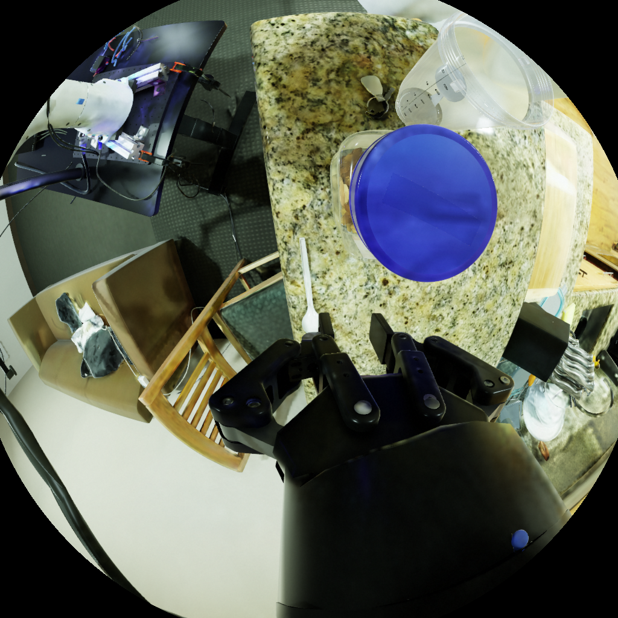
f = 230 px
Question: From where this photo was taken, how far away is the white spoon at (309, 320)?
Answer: ~37.0 cm.

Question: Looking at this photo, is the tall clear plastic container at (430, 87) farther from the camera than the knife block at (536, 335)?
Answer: Nope.

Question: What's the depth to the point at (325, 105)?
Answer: ~21.4 cm.

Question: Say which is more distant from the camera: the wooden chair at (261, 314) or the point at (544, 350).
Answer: The wooden chair at (261, 314).

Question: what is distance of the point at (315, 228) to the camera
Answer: ~30.5 cm.

